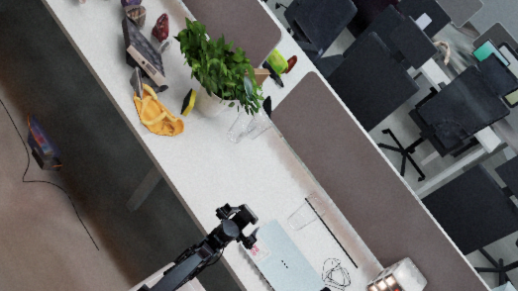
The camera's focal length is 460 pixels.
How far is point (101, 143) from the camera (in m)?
2.511
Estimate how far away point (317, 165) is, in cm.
206.5
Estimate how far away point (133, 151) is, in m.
2.600
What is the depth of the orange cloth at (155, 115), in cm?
177.0
